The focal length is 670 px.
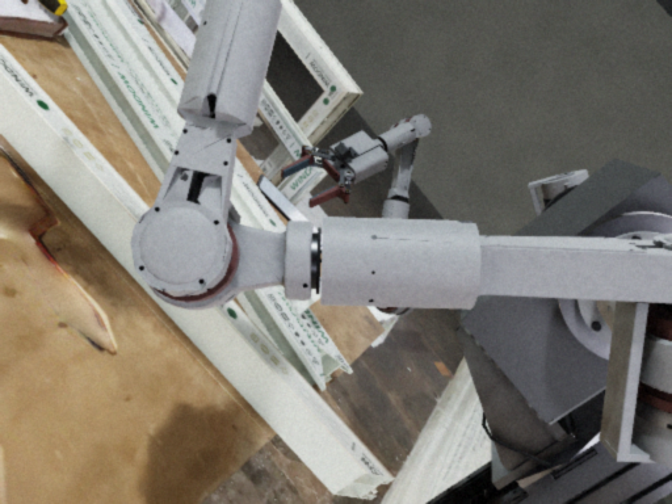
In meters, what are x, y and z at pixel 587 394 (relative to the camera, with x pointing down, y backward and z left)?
(0.167, -0.786, -0.294)

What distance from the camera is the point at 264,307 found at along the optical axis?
2.899ft

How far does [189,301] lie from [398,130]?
93.2cm

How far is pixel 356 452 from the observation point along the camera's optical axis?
76.7 cm

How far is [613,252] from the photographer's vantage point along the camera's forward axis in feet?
1.569

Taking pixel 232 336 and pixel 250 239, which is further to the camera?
pixel 232 336

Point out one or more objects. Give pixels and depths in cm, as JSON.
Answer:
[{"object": "long white profile", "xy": [103, 200], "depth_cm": 71.6}]

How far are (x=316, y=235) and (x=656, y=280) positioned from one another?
0.806ft

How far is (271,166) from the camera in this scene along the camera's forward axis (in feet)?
5.038

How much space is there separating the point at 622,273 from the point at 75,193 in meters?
0.545

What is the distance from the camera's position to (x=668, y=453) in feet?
1.660

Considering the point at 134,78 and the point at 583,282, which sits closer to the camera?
the point at 583,282

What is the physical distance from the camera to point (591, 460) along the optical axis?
866mm

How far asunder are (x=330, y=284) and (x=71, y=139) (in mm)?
401

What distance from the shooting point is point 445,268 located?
47.2 cm

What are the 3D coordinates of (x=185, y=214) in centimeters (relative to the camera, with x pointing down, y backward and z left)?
(-2.5, -44.5, 10.0)

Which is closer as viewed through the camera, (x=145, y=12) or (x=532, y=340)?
(x=532, y=340)

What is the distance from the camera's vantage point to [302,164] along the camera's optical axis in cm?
127.0
